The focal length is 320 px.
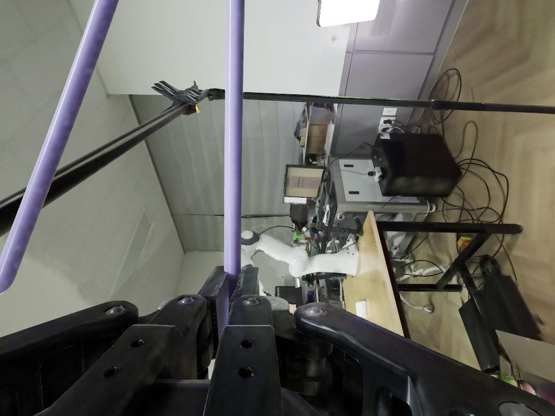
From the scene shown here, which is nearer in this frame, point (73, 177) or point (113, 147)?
point (73, 177)

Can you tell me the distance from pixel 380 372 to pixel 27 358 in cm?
7.8

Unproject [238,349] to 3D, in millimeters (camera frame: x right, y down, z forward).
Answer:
(-8, 28, 62)

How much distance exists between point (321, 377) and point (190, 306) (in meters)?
0.04

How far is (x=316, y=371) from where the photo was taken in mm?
87

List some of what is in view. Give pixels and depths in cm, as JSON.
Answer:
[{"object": "black clothes rack", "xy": [191, 94], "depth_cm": 74.1}, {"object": "light purple coat hanger", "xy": [48, 163], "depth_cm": 12.1}]

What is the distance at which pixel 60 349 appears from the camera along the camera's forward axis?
0.247 ft

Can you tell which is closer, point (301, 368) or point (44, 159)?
point (301, 368)

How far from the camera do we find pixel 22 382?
2.74 inches

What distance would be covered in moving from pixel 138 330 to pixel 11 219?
0.22 meters

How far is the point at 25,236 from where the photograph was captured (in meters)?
0.12

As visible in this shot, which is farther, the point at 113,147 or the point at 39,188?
the point at 113,147

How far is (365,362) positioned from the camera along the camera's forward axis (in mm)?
71

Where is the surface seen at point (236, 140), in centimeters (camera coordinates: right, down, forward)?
(-1.6, -2.6, 12.2)

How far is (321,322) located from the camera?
82mm

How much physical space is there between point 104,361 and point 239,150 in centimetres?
8.4

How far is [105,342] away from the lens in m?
0.08

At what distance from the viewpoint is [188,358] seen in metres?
0.08
